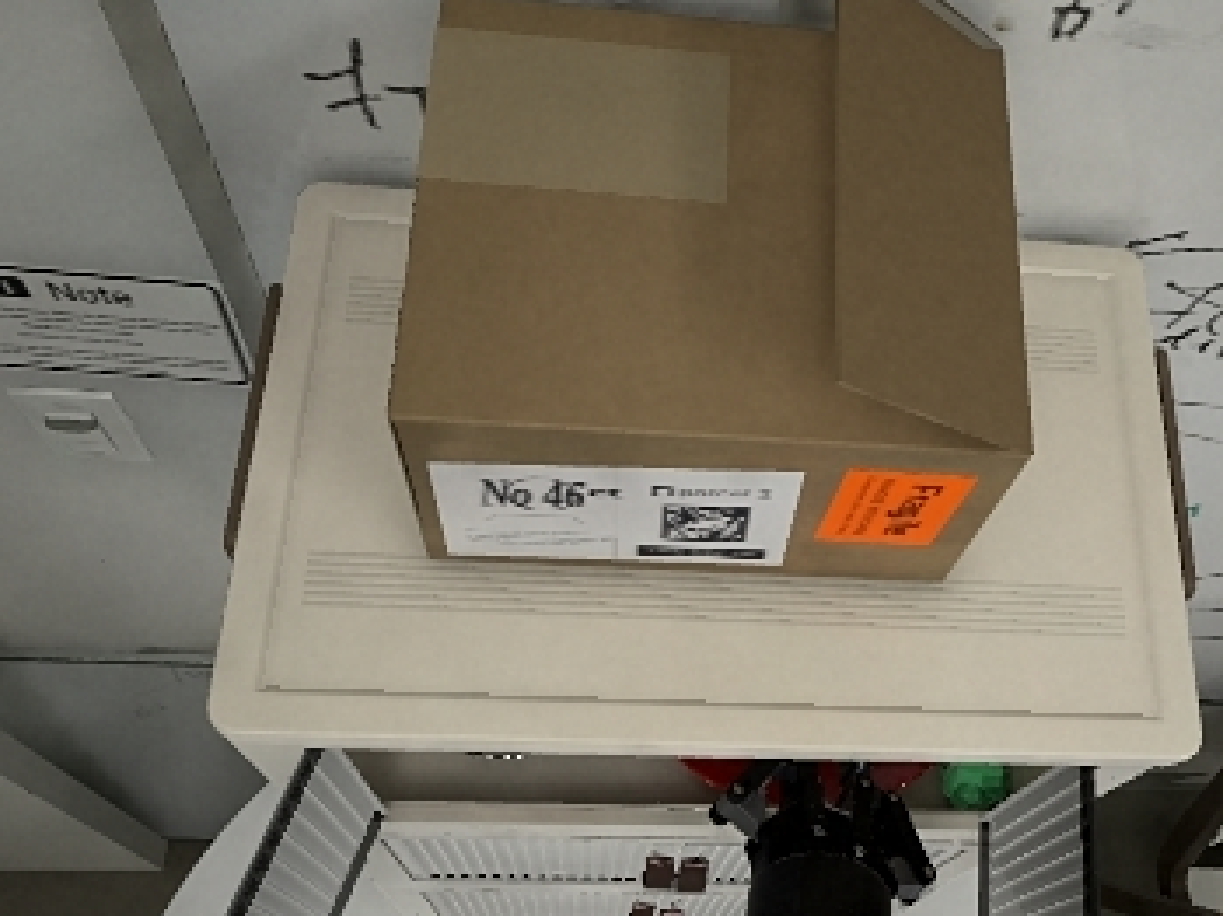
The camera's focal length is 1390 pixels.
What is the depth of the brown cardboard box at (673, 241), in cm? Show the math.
Physical size ≈ 25.2 cm
Endpoints: (409, 230), (1019, 257)
Size in the image = √((1019 − 409)² + (257 − 230)²) = 611 px
Depth = focal length × physical size ÷ size in the image = 1390 × 25.2 ÷ 611 = 57.3 cm
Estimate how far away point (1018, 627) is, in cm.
69.9
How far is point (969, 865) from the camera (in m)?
1.028
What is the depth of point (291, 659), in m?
0.638
